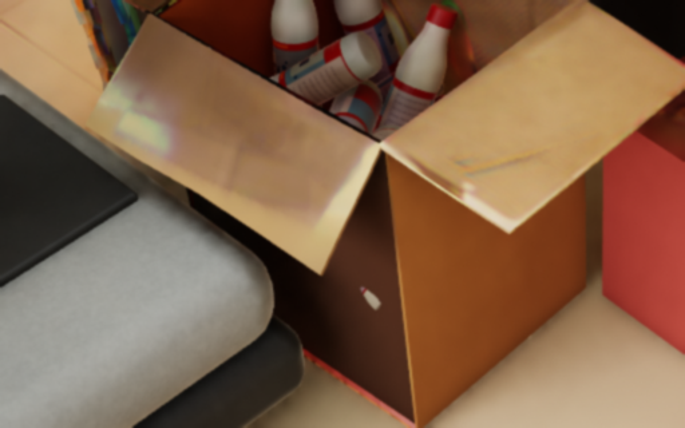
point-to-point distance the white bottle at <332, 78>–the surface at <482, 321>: 24 centimetres
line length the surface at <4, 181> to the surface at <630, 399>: 55 centimetres
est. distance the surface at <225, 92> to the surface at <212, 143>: 4 centimetres
